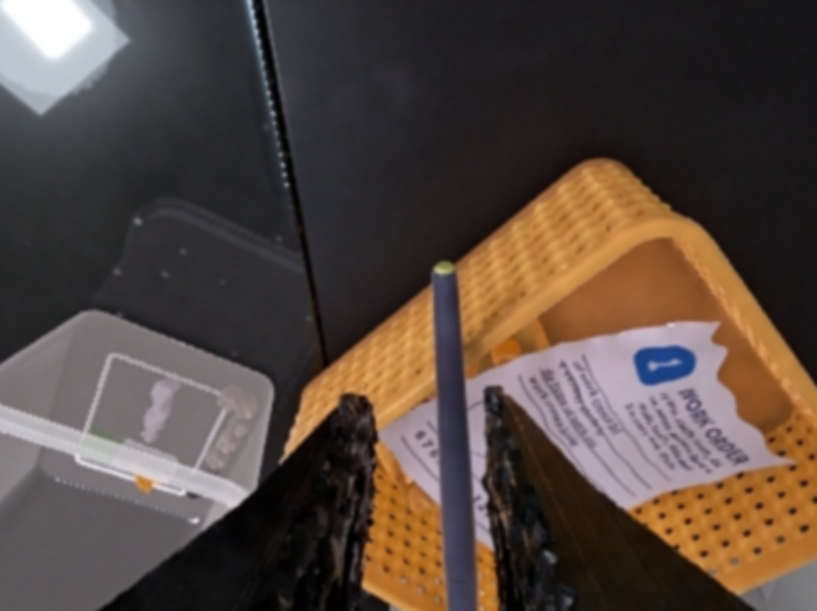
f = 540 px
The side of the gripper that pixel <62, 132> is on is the left.
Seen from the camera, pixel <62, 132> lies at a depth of 13.6 centimeters.
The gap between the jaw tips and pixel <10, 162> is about 13.1 centimeters.
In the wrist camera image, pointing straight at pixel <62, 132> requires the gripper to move up.
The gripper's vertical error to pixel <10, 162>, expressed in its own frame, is 2.8 centimeters up.
